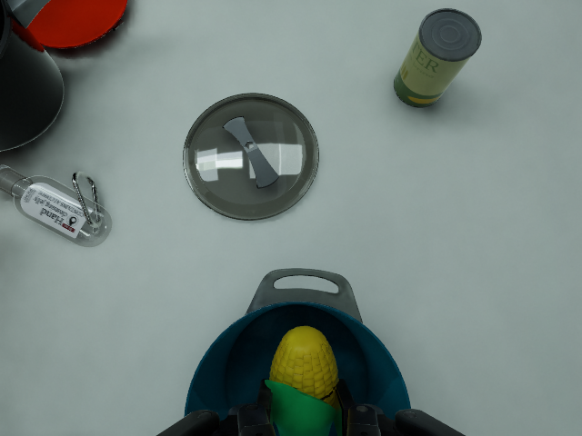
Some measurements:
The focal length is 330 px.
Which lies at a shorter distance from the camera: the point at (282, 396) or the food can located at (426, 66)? That's the point at (282, 396).
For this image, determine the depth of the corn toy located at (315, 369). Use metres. Roughly 0.162 metres from the viewpoint.
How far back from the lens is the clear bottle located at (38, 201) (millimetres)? It's about 252 millimetres away.
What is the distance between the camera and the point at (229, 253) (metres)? Depth: 0.264 metres.
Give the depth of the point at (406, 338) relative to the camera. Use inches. Its depth is about 9.9 inches.
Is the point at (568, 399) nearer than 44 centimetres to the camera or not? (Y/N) Y.
